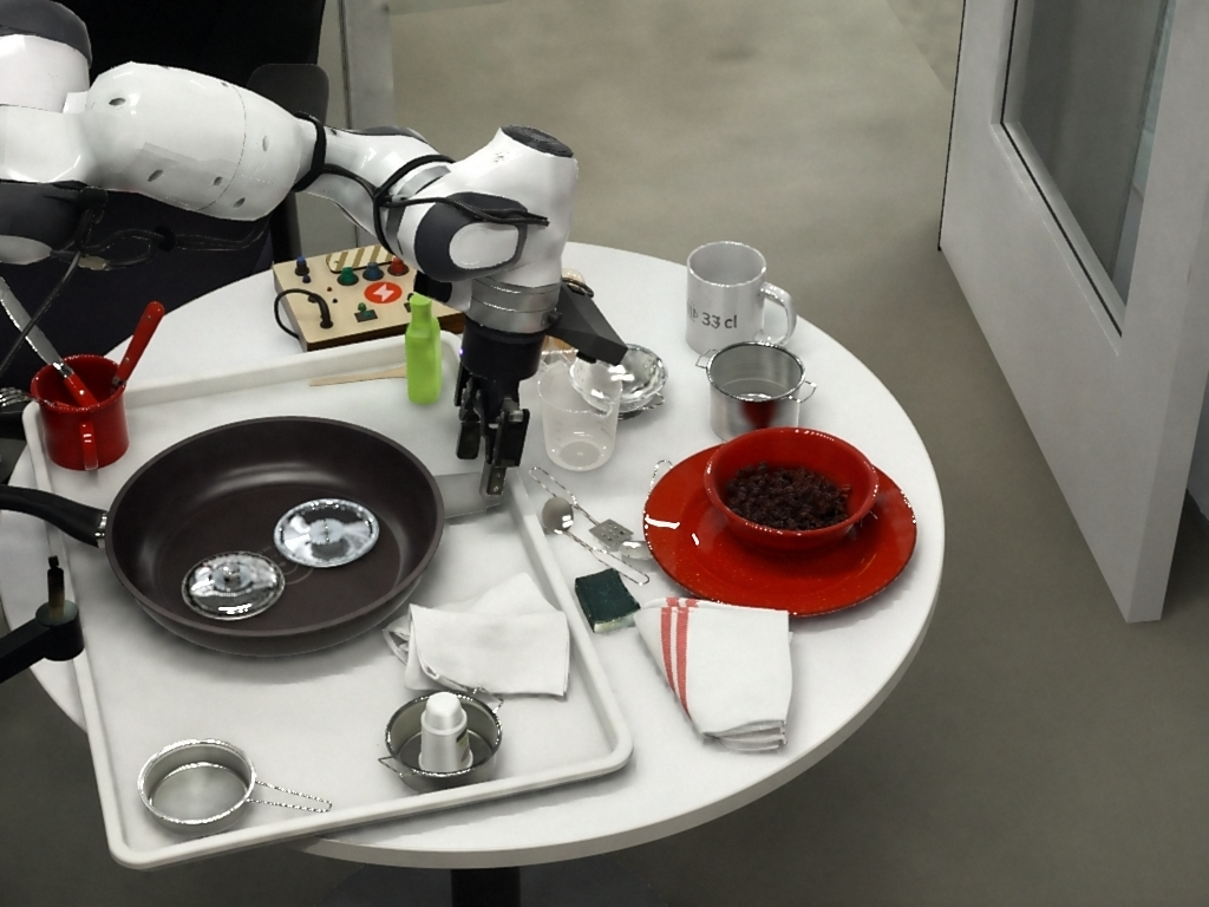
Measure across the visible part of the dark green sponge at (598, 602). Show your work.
Physical size ≈ 4.6 cm
Edge pixels: (583, 610), (628, 589)
Size in pixels = √((628 - 583)² + (610 - 589)²) = 50 px
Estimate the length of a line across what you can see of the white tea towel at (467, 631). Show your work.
Physical size ≈ 16.9 cm
Edge pixels: (383, 628), (569, 635)
Size in pixels = √((569 - 383)² + (635 - 628)²) = 186 px
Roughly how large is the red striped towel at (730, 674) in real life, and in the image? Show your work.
Physical size ≈ 11.7 cm
Edge pixels: (662, 673), (791, 675)
Size in pixels = √((791 - 662)² + (675 - 673)²) = 129 px
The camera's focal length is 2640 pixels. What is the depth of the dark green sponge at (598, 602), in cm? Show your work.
Distance = focal length × physical size / size in pixels = 2640 × 4.6 / 50 = 242.9 cm
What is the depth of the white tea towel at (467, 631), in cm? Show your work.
Distance = focal length × physical size / size in pixels = 2640 × 16.9 / 186 = 239.9 cm
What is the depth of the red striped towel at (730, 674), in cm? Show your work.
Distance = focal length × physical size / size in pixels = 2640 × 11.7 / 129 = 239.4 cm
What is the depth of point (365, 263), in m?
2.811
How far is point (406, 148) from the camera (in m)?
2.366
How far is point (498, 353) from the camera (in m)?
2.420
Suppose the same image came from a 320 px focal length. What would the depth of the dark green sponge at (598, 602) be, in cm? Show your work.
Distance = focal length × physical size / size in pixels = 320 × 4.6 / 50 = 29.4 cm
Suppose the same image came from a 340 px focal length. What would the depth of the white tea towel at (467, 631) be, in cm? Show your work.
Distance = focal length × physical size / size in pixels = 340 × 16.9 / 186 = 30.9 cm
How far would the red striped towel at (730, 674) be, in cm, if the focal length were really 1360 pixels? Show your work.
Distance = focal length × physical size / size in pixels = 1360 × 11.7 / 129 = 123.3 cm
